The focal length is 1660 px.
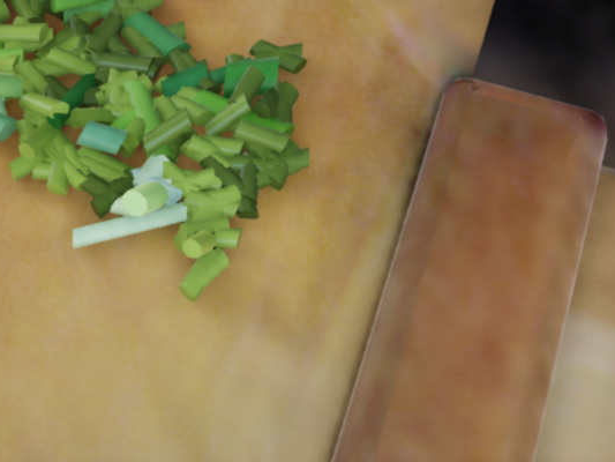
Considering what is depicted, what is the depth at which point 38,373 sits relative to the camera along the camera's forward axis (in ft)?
0.966

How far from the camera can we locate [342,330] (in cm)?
30.4

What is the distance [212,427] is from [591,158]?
8.6cm

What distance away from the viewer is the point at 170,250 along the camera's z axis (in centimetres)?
31.1

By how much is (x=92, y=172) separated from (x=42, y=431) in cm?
5.4

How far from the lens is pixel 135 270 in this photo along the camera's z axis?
30.8 centimetres

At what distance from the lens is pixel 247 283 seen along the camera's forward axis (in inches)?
12.13

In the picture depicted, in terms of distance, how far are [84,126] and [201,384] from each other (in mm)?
58

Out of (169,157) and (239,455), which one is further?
(169,157)

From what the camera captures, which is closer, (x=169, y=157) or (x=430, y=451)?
(x=430, y=451)

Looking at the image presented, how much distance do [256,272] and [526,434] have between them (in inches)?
2.48

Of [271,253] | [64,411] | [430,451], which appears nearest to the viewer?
[430,451]

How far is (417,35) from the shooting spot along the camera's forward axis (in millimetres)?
345

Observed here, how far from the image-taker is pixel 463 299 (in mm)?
286

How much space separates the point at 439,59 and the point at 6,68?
8.8 cm

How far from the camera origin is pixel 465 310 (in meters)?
0.285

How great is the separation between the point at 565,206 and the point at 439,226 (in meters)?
0.024

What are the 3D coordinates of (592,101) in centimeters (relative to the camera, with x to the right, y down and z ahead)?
(5.8, -2.6, 33.6)

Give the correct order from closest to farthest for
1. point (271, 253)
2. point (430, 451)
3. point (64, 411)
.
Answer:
point (430, 451), point (64, 411), point (271, 253)

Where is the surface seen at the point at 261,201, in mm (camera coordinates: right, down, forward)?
(-9, -6, 319)

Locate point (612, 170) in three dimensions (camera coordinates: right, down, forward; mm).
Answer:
(60, -12, 327)

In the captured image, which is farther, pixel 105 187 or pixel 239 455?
pixel 105 187

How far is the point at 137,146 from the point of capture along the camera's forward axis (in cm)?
32.4
